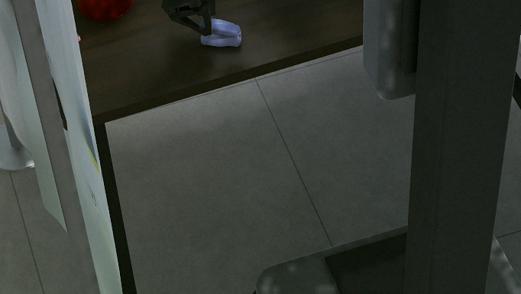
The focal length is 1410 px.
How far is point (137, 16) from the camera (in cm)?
239.0
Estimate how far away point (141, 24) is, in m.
2.377
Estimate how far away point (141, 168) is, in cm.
312.7
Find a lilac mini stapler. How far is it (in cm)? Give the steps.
Location: (227, 35)
Edge pixels: (219, 46), (223, 20)
Size in pixels = sqrt((223 - 219)**2 + (46 - 20)**2) = 26 px
Physical size ~ 4.5 cm
Distance from the camera = focal length * physical size / size in pixels = 1410 * 4.5 / 26 = 244.0 cm
